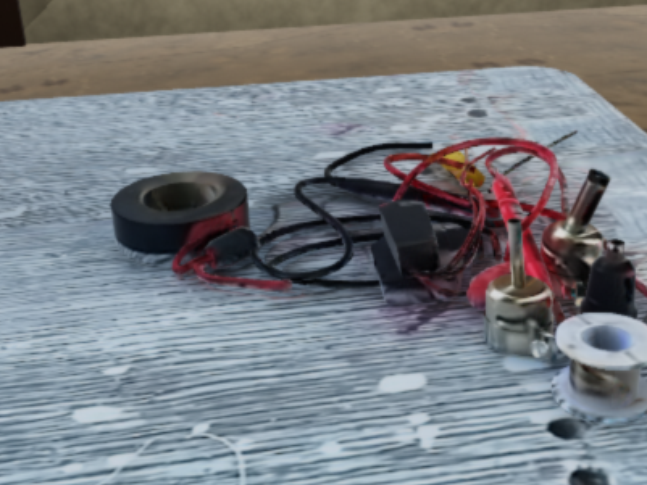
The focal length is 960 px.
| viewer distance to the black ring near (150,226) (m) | 0.40 |
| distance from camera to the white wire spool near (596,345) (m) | 0.32 |
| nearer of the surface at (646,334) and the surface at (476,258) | surface at (646,334) |
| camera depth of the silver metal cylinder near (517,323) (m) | 0.33 |
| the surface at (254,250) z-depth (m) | 0.41 |
